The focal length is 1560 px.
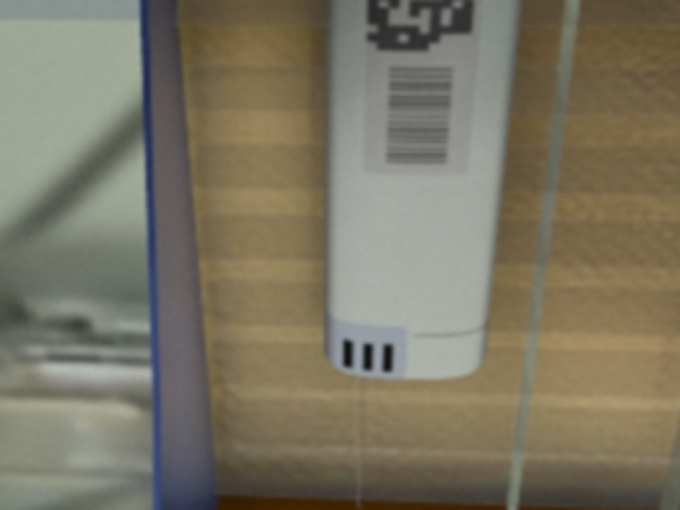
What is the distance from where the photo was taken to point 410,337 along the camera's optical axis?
23.6cm

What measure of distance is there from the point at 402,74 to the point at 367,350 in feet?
0.173

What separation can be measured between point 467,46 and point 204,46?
0.124 feet

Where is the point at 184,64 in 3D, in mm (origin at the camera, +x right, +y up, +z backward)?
(-22, 27, -216)

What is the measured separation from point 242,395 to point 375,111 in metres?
0.075

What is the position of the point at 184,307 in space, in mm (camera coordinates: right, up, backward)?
(-22, -8, -225)

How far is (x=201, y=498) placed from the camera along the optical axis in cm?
25.5

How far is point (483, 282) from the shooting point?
23.0 centimetres

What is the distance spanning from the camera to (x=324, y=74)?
207mm

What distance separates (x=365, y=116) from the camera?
20.7 centimetres

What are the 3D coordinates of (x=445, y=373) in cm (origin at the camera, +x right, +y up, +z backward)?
(1.6, -1.8, -24.2)

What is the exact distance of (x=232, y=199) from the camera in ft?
0.767

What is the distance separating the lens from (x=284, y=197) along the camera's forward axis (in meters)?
0.233

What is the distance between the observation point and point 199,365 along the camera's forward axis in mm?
247

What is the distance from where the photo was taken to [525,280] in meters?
0.244
